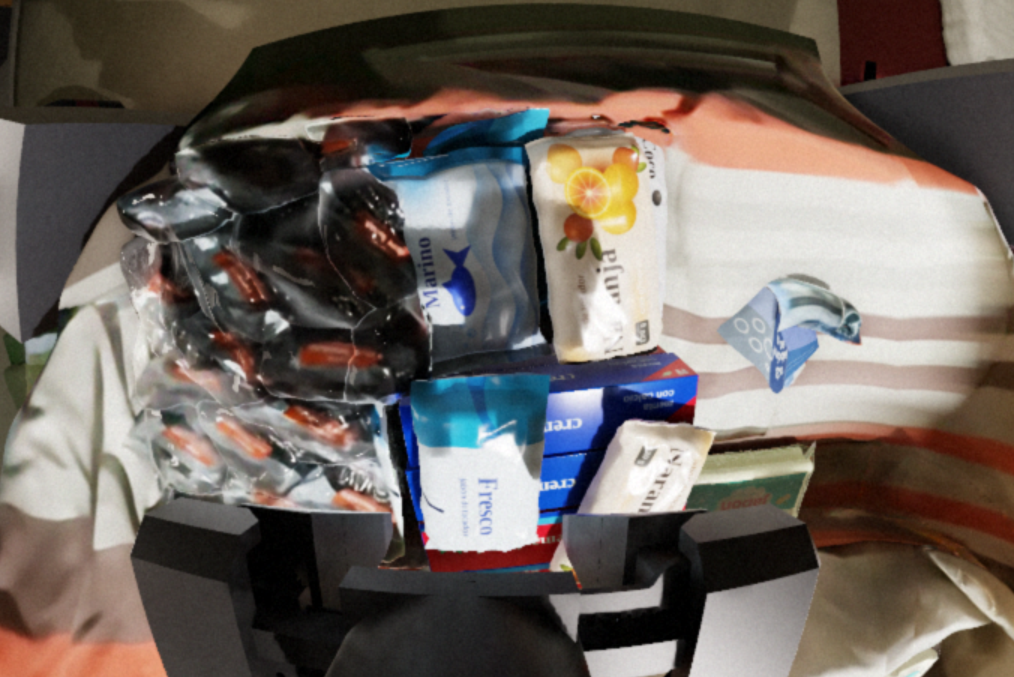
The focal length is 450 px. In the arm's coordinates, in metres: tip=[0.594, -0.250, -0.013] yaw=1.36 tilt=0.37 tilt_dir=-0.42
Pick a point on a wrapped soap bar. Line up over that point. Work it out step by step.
Wrapped soap bar: at (492, 431)
Spot straight below the gripper: (481, 497)
Gap right in the image ≈ 0.006 m
Gap up in the image ≈ 0.035 m
Image right, in the arm's axes = (cos(yaw), sin(yaw)) = (cos(1.36), sin(1.36)) = (0.209, 0.978)
Image up, in the arm's axes = (-sin(yaw), cos(yaw)) = (-0.978, 0.209)
Move = gap right * image right + gap up * image up = 0.006 * (0.209, 0.978) + 0.035 * (-0.978, 0.209) = (-0.033, 0.013) m
New position = tip + move = (0.594, -0.250) + (-0.033, 0.013) = (0.561, -0.237) m
Distance to move = sqrt((-0.033)^2 + 0.013^2) = 0.035 m
Lined up before the move (within 0.02 m)? 0.035 >= 0.02, so no
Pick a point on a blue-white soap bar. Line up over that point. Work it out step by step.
Blue-white soap bar: at (447, 230)
Spot straight below the gripper: (481, 497)
Gap right in the image ≈ -0.020 m
Gap up in the image ≈ 0.113 m
Image right, in the arm's axes = (cos(yaw), sin(yaw)) = (cos(1.36), sin(1.36)) = (0.209, 0.978)
Image up, in the arm's axes = (-sin(yaw), cos(yaw)) = (-0.978, 0.209)
Move = gap right * image right + gap up * image up = -0.020 * (0.209, 0.978) + 0.113 * (-0.978, 0.209) = (-0.115, 0.004) m
New position = tip + move = (0.594, -0.250) + (-0.115, 0.004) = (0.479, -0.246) m
Distance to move = sqrt((-0.115)^2 + 0.004^2) = 0.115 m
Lined up before the move (within 0.02 m)? 0.115 >= 0.02, so no
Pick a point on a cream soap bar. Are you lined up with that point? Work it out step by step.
Cream soap bar: at (602, 255)
Spot straight below the gripper: (481, 497)
Gap right in the image ≈ 0.053 m
Gap up in the image ≈ 0.103 m
Image right, in the arm's axes = (cos(yaw), sin(yaw)) = (cos(1.36), sin(1.36)) = (0.209, 0.978)
Image up, in the arm's axes = (-sin(yaw), cos(yaw)) = (-0.978, 0.209)
Move = gap right * image right + gap up * image up = 0.053 * (0.209, 0.978) + 0.103 * (-0.978, 0.209) = (-0.090, 0.073) m
New position = tip + move = (0.594, -0.250) + (-0.090, 0.073) = (0.504, -0.177) m
Distance to move = sqrt((-0.090)^2 + 0.073^2) = 0.116 m
Lined up (within 0.02 m)? 0.116 >= 0.02, so no
